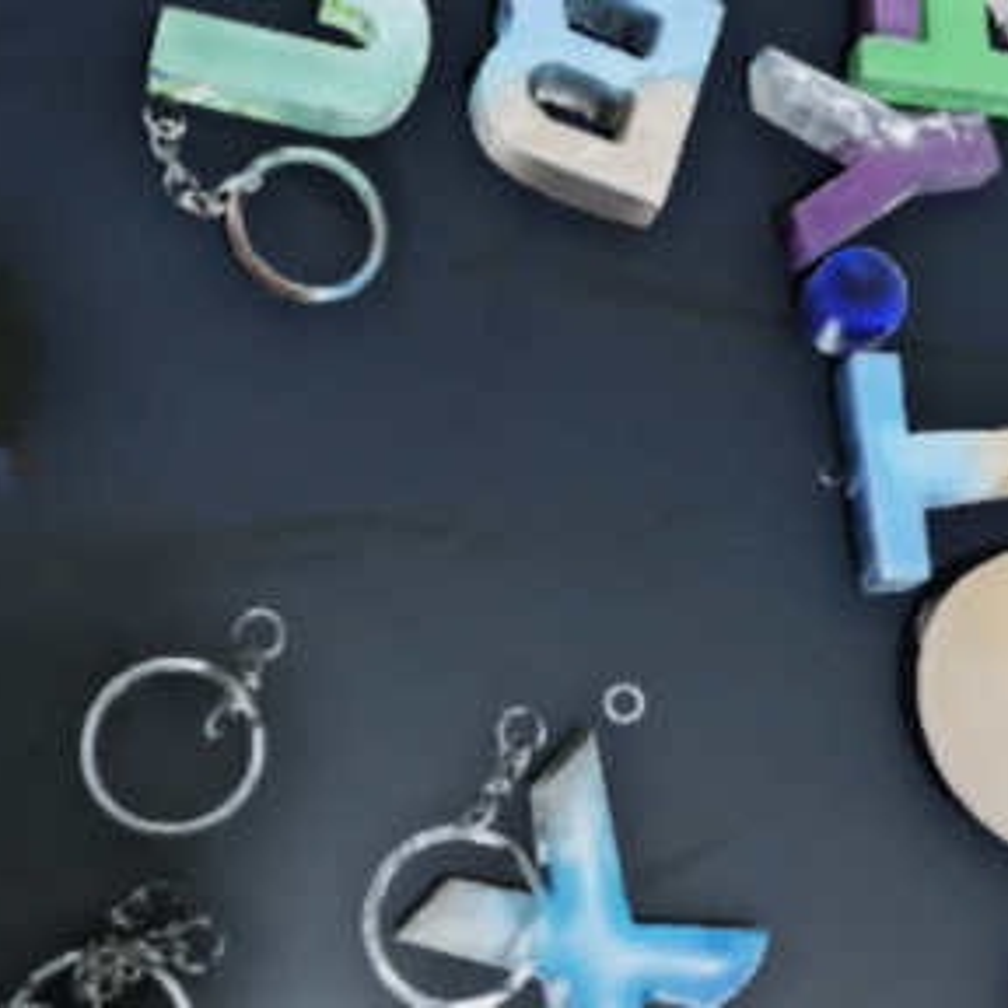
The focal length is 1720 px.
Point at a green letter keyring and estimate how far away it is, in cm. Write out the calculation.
Pixel: (369, 75)
Edges: (151, 68), (423, 68)
Span in pixels = 423 - 151 = 272 px
Actual span ~ 4.6 cm
Distance from the camera = focal length * actual span / span in pixels = 1720 * 4.6 / 272 = 29.1 cm
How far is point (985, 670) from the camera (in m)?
0.304
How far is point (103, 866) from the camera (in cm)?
26.4
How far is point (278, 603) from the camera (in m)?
0.281
